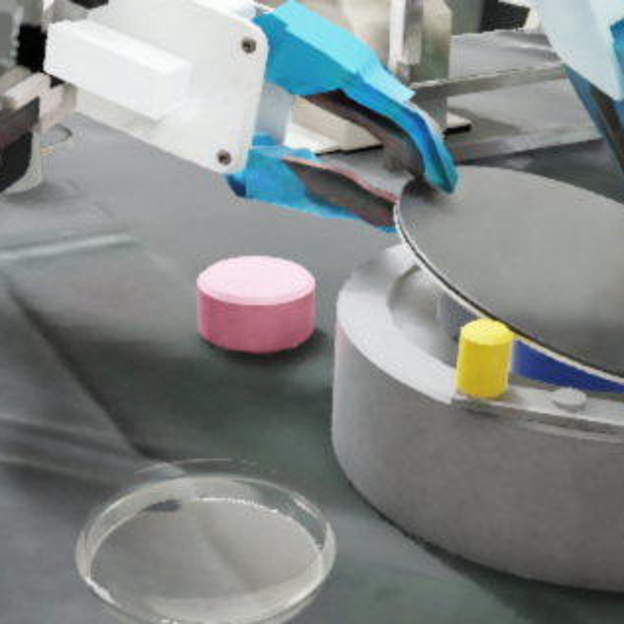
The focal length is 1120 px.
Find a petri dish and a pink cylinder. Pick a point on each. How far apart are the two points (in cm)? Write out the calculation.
Petri dish: pixel (243, 510), depth ≈ 45.4 cm
Pink cylinder: pixel (280, 306), depth ≈ 57.0 cm
Offset across the image ≈ 9.1 cm
Depth offset = 57.0 - 45.4 = 11.6 cm
Total distance = √(offset across the image² + depth offset²) = √(9.1² + 11.6²) = 14.7 cm
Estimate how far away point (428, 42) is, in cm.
90.0
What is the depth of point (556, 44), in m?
0.407
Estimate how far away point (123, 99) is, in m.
0.494
